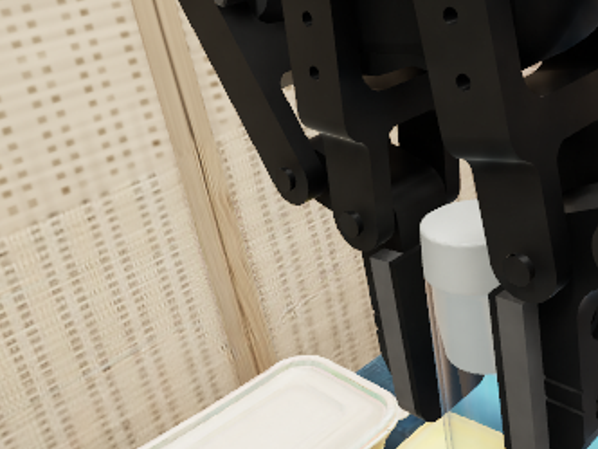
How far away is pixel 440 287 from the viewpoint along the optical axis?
129mm

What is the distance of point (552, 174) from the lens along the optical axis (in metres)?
0.102

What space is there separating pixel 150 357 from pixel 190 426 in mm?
441

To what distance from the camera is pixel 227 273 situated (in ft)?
3.289

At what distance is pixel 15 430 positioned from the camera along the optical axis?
0.886 metres

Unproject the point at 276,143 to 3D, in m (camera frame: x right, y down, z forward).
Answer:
(-0.004, -0.016, 0.147)

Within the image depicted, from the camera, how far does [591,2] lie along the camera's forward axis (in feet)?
0.308

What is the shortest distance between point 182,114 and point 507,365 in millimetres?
835

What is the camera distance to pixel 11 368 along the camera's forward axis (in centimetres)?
86.9

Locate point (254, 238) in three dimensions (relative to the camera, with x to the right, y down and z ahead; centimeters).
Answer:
(-5.7, 1.8, 100.8)

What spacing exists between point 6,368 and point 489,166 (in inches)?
33.61

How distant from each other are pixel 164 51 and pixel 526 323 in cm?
83.2

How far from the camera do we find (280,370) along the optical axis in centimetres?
58.8

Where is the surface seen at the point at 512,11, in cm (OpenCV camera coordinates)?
(2.8, -2.8, 9.4)

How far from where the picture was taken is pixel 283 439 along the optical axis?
51.2cm

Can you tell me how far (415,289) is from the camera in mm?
139
